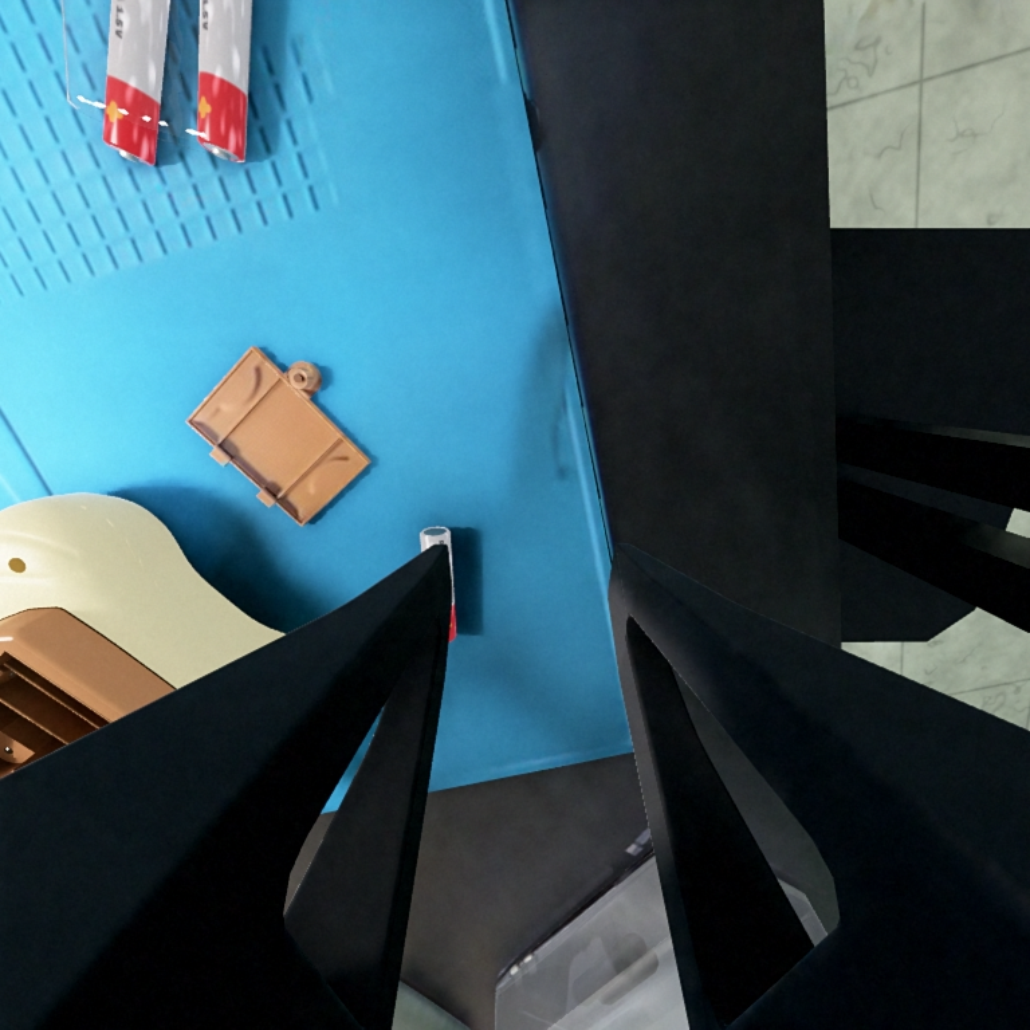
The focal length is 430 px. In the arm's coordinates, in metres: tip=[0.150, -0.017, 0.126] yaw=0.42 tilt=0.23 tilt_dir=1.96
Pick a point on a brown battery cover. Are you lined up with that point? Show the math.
Brown battery cover: pixel (290, 468)
Spot straight below the gripper: (523, 489)
Gap right in the picture ≈ -0.080 m
Gap up in the picture ≈ 0.008 m
Picture right, in the arm's axes = (cos(yaw), sin(yaw)) = (cos(0.42), sin(0.42)) = (0.913, 0.408)
Picture up, in the arm's axes = (-sin(yaw), cos(yaw)) = (-0.408, 0.913)
Move = gap right · picture right + gap up · picture up = -0.080 · (0.913, 0.408) + 0.008 · (-0.408, 0.913) = (-0.076, -0.025) m
Goal = tip + move = (0.150, -0.017) + (-0.076, -0.025) = (0.074, -0.042) m
Distance to move = √((-0.076)² + (-0.025)²) = 0.080 m
Lined up (within 0.02 m)? 0.080 ≥ 0.02, so no
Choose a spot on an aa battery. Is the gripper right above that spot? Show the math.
Aa battery: pixel (136, 136)
Spot straight below the gripper: (523, 489)
Gap right in the picture ≈ -0.102 m
Gap up in the picture ≈ 0.098 m
Picture right, in the arm's axes = (cos(yaw), sin(yaw)) = (cos(0.42), sin(0.42)) = (0.913, 0.408)
Picture up, in the arm's axes = (-sin(yaw), cos(yaw)) = (-0.408, 0.913)
Move = gap right · picture right + gap up · picture up = -0.102 · (0.913, 0.408) + 0.098 · (-0.408, 0.913) = (-0.133, 0.048) m
Goal = tip + move = (0.150, -0.017) + (-0.133, 0.048) = (0.017, 0.031) m
Distance to move = √((-0.133)² + 0.048²) = 0.141 m
Lined up (within 0.02 m)? 0.141 ≥ 0.02, so no
